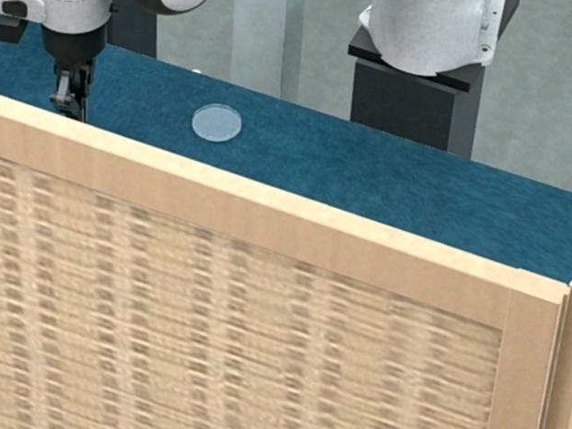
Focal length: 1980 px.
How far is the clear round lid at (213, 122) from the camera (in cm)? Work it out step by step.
Real span ≈ 6.1 cm
Opposite edges: (192, 122), (240, 122)
Apparent span = 240 − 192 = 48 px
Distance from the camera = focal length × real span / apparent span = 1980 × 6.1 / 48 = 251.6 cm
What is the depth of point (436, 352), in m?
1.067
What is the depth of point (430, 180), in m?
2.440
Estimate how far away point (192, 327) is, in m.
1.140
